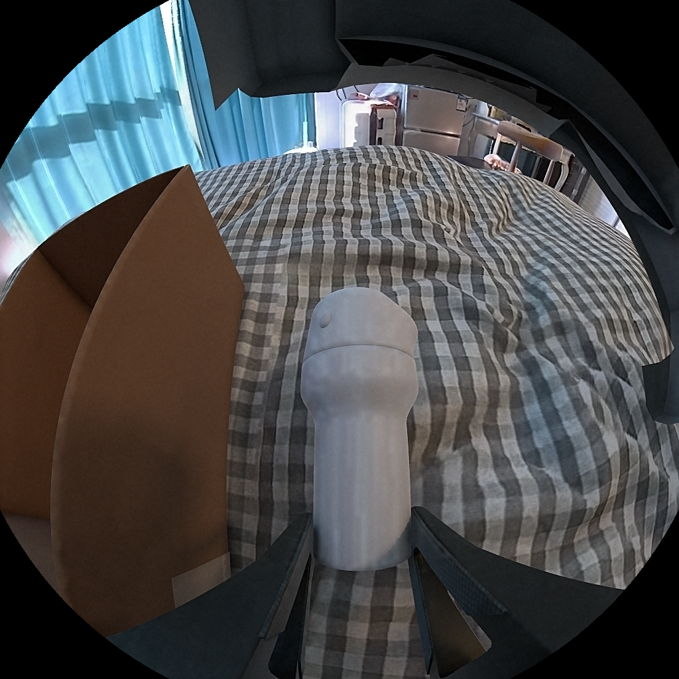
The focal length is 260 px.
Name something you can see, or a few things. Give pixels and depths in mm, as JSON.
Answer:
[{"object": "white cylinder", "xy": [367, 494], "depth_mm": 66}]

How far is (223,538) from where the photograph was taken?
103mm

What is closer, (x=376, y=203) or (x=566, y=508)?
(x=566, y=508)

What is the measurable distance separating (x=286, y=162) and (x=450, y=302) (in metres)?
0.338

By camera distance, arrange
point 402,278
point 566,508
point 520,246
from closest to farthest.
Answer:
point 566,508
point 402,278
point 520,246

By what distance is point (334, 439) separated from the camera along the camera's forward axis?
77 millimetres

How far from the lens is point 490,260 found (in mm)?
215

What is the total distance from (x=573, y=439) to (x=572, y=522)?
1.72 inches

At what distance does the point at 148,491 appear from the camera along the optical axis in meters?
0.062

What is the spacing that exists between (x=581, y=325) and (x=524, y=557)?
6.34 inches

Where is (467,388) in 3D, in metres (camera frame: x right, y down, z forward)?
(0.072, 0.027, 0.133)

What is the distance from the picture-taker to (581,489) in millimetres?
72

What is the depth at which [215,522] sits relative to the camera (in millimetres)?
100

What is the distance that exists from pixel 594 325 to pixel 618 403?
6.5cm

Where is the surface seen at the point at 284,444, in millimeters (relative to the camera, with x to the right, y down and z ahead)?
(-30, 57, 133)

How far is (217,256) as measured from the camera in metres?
0.145

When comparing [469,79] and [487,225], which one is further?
[487,225]

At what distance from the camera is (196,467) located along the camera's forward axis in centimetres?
9.8
